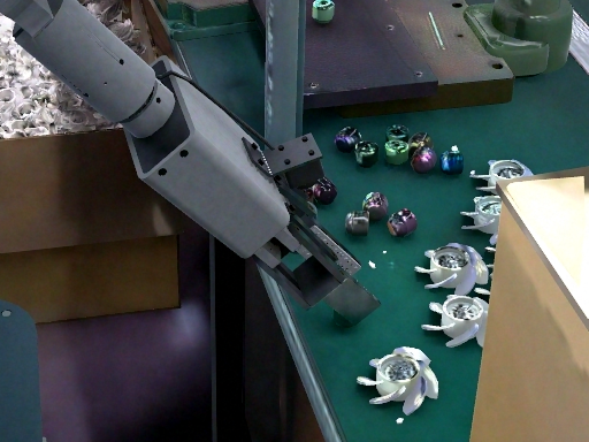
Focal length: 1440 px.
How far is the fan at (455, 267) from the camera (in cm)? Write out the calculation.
Actual span: about 4.0 cm
Endpoints: (432, 280), (479, 254)
Span in pixels = sqrt((479 - 432)^2 + (280 - 254)^2) = 54 px
Distance = focal length * actual span / span in pixels = 1440 * 4.0 / 54 = 106.7 cm
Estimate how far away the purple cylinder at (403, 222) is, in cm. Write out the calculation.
Actual span: about 2.2 cm
Endpoints: (389, 230), (415, 217)
Span in pixels = sqrt((415 - 389)^2 + (230 - 217)^2) = 29 px
Distance = focal length * actual span / span in pixels = 1440 * 2.2 / 29 = 109.2 cm
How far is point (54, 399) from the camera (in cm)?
199.8
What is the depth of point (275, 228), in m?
0.871
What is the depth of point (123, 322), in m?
2.136
